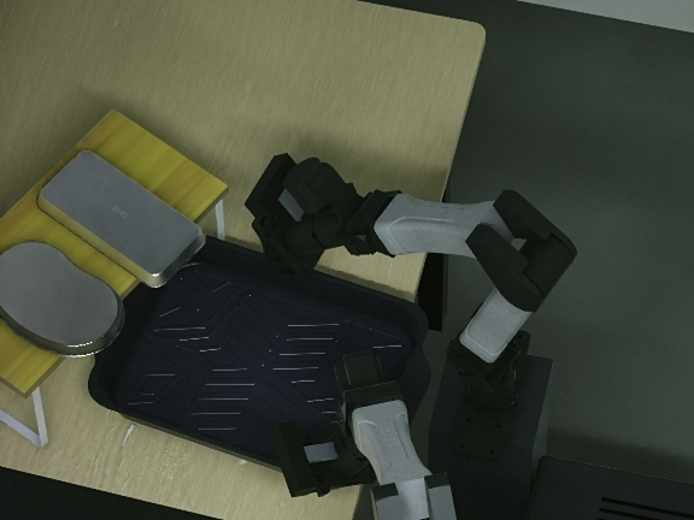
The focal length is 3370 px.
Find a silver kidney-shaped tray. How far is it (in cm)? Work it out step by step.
Pixel: (59, 297)
Edges: (26, 341), (78, 267)
Size in pixels = √((78 − 26)² + (341 − 267)²) = 90 px
Physical size ≈ 12.0 cm
Depth = focal length × physical size / size in pixels = 3370 × 12.0 / 90 = 449.3 cm
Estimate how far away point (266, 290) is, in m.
4.51
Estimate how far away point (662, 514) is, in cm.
448.4
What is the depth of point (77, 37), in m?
4.77
